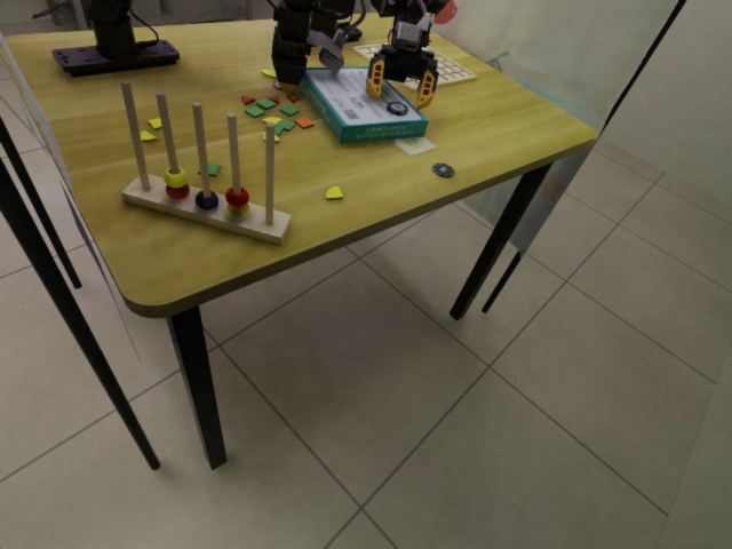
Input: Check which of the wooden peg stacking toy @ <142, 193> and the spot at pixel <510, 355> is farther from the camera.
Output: spot at pixel <510, 355>
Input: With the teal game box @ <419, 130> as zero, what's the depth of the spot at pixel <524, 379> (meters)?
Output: 0.592
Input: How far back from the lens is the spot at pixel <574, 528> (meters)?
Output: 1.102
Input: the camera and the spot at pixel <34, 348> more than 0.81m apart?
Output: Yes
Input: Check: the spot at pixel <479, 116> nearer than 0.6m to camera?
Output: No
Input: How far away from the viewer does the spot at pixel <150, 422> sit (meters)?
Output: 1.092
